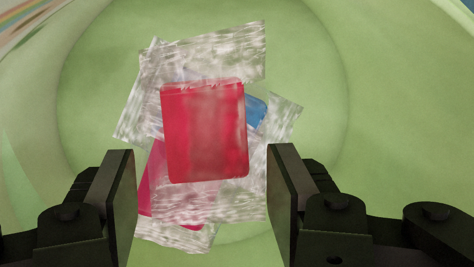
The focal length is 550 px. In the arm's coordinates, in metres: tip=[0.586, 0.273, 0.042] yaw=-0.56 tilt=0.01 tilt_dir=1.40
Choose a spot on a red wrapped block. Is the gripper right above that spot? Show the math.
Red wrapped block: at (210, 87)
Spot straight below the gripper: (200, 136)
Error right in the image ≈ 0.005 m
Error up in the image ≈ 0.017 m
Image right, in the arm's axes = (cos(yaw), sin(yaw)) = (cos(-0.56), sin(-0.56)) = (0.847, -0.531)
Image up, in the arm's axes = (-sin(yaw), cos(yaw)) = (0.531, 0.847)
Move = error right × image right + error up × image up = 0.005 × (0.847, -0.531) + 0.017 × (0.531, 0.847) = (0.013, 0.012) m
Target = tip + move = (0.586, 0.273) + (0.013, 0.012) = (0.599, 0.285) m
Length of the move = √(0.013² + 0.012²) = 0.018 m
Lined up (within 0.02 m)? 0.018 < 0.02, so yes
